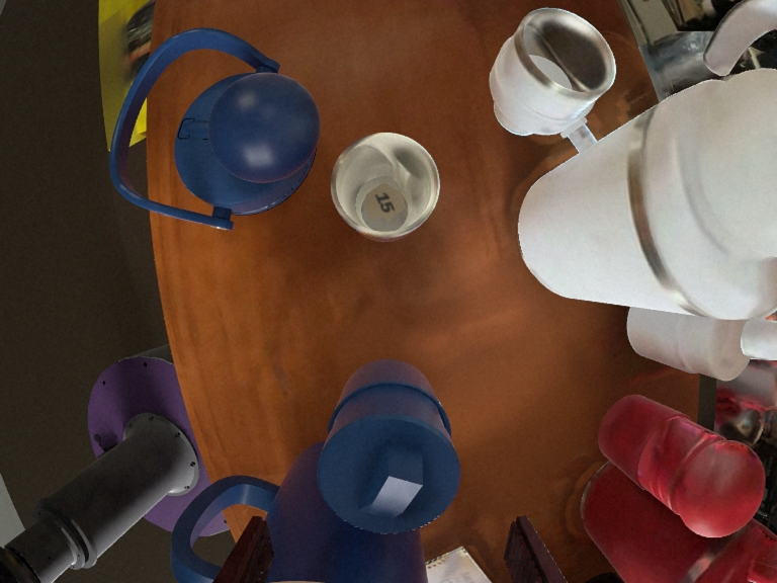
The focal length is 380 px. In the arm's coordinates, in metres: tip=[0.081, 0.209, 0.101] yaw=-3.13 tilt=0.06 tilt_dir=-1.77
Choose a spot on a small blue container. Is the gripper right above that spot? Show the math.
Small blue container: pixel (372, 451)
Where the gripper would land: (388, 507)
Gap right in the image ~ -0.008 m
Gap up in the image ~ 0.019 m
Image right, in the arm's axes = (cos(yaw), sin(yaw)) = (cos(-3.13), sin(-3.13)) = (-1.000, -0.012)
Image up, in the arm's axes = (-sin(yaw), cos(yaw)) = (0.012, -1.000)
Move = gap right * image right + gap up * image up = -0.008 * (-1.000, -0.012) + 0.019 * (0.012, -1.000) = (0.008, -0.019) m
Goal = tip + move = (0.081, 0.209) + (0.008, -0.019) = (0.089, 0.190) m
Length of the move = sqrt(0.008**2 + (-0.019)**2) = 0.021 m
Lined up (within 0.02 m)? 0.021 >= 0.02, so no
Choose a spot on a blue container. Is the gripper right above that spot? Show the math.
Blue container: pixel (244, 202)
Where the gripper would land: (388, 507)
Gap right in the image ~ -0.111 m
Gap up in the image ~ 0.160 m
Image right, in the arm's axes = (cos(yaw), sin(yaw)) = (cos(-3.13), sin(-3.13)) = (-1.000, -0.012)
Image up, in the arm's axes = (-sin(yaw), cos(yaw)) = (0.012, -1.000)
Move = gap right * image right + gap up * image up = -0.111 * (-1.000, -0.012) + 0.160 * (0.012, -1.000) = (0.113, -0.159) m
Goal = tip + move = (0.081, 0.209) + (0.113, -0.159) = (0.194, 0.050) m
Length of the move = sqrt(0.113**2 + (-0.159)**2) = 0.195 m
Lined up (within 0.02 m)? 0.195 >= 0.02, so no
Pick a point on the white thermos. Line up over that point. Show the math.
White thermos: pixel (610, 261)
Where the gripper would land: (388, 507)
Gap right in the image ~ 0.124 m
Gap up in the image ~ 0.112 m
Image right, in the arm's axes = (cos(yaw), sin(yaw)) = (cos(-3.13), sin(-3.13)) = (-1.000, -0.012)
Image up, in the arm's axes = (-sin(yaw), cos(yaw)) = (0.012, -1.000)
Move = gap right * image right + gap up * image up = 0.124 * (-1.000, -0.012) + 0.112 * (0.012, -1.000) = (-0.123, -0.113) m
Goal = tip + move = (0.081, 0.209) + (-0.123, -0.113) = (-0.042, 0.096) m
Length of the move = sqrt((-0.123)**2 + (-0.113)**2) = 0.167 m
Lined up to begin with (within 0.02 m)? 0.167 >= 0.02, so no
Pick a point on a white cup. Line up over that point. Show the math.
White cup: pixel (579, 63)
Where the gripper would land: (388, 507)
Gap right in the image ~ 0.132 m
Gap up in the image ~ 0.251 m
Image right, in the arm's axes = (cos(yaw), sin(yaw)) = (cos(-3.13), sin(-3.13)) = (-1.000, -0.012)
Image up, in the arm's axes = (-sin(yaw), cos(yaw)) = (0.012, -1.000)
Move = gap right * image right + gap up * image up = 0.132 * (-1.000, -0.012) + 0.251 * (0.012, -1.000) = (-0.129, -0.253) m
Goal = tip + move = (0.081, 0.209) + (-0.129, -0.253) = (-0.048, -0.044) m
Length of the move = sqrt((-0.129)**2 + (-0.253)**2) = 0.284 m
Lined up to begin with (within 0.02 m)? 0.284 >= 0.02, so no
